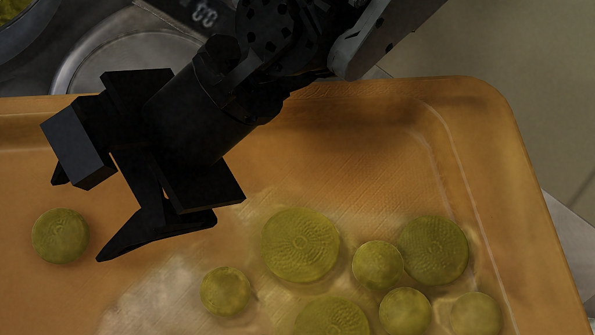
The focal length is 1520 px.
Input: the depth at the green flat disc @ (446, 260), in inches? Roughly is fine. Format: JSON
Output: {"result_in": 40}
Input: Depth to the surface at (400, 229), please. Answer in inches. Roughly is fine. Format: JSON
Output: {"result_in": 41}
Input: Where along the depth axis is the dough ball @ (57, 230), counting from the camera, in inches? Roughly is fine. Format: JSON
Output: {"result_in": 39}
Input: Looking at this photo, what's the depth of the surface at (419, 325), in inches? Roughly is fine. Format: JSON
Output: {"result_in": 39}
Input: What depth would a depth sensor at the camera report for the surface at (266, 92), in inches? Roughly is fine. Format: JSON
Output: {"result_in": 37}
